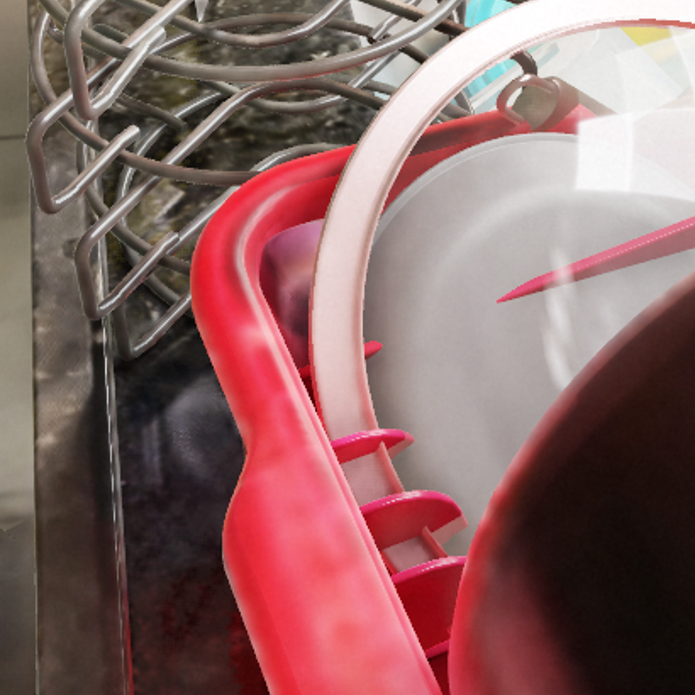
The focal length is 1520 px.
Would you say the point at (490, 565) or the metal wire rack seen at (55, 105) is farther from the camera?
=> I'd go with the metal wire rack seen at (55, 105).
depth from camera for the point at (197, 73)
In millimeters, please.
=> It's 459 mm away.
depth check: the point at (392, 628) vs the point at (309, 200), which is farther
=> The point at (309, 200) is farther.
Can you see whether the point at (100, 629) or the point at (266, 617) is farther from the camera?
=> The point at (100, 629) is the more distant one.
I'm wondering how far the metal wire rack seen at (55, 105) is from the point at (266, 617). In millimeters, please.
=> Close to 181 mm.
